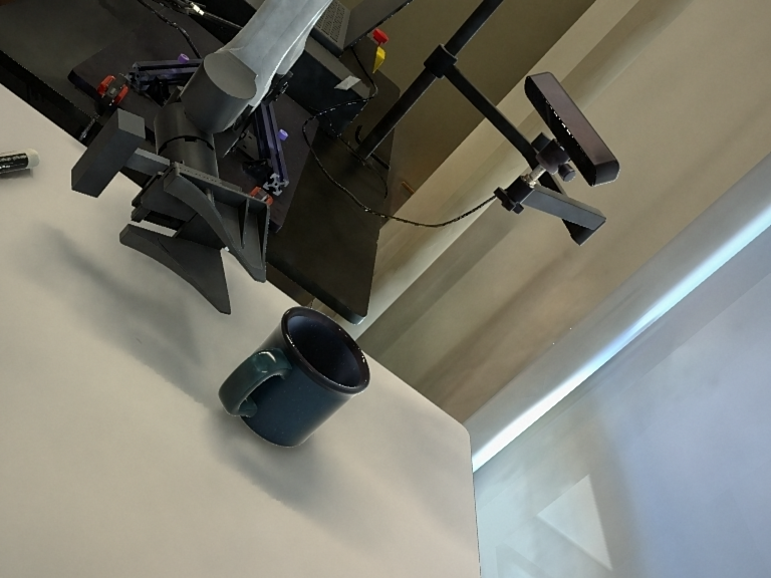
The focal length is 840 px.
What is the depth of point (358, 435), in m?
0.90
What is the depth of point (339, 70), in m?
1.48
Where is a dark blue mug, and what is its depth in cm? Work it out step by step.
Location: (280, 386)
Opposite edges: (254, 431), (344, 329)
Span in the image = √((344 - 254)² + (431 - 329)²) = 136 px
Real span ≈ 13.3 cm
Depth = focal length · real span / span in the image = 840 · 13.3 / 136 = 82.1 cm
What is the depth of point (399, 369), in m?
1.95
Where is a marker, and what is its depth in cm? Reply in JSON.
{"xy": [7, 161], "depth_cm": 78.5}
